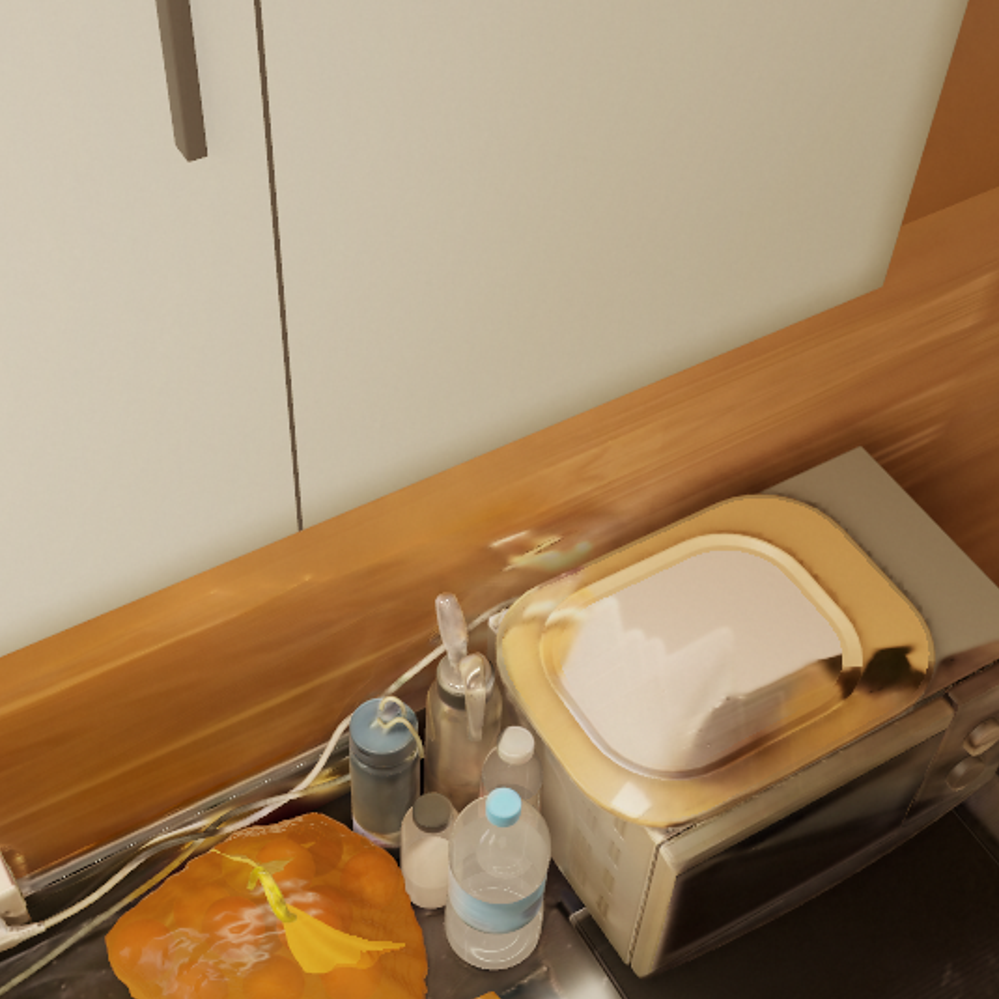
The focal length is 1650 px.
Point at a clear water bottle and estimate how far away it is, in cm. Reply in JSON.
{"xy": [478, 891], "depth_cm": 144.7}
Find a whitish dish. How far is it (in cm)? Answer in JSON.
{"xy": [710, 647], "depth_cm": 148.9}
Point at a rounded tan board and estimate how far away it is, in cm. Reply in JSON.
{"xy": [852, 581], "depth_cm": 155.1}
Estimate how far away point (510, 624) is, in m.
1.497
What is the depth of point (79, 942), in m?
1.562
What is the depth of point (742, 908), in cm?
154.3
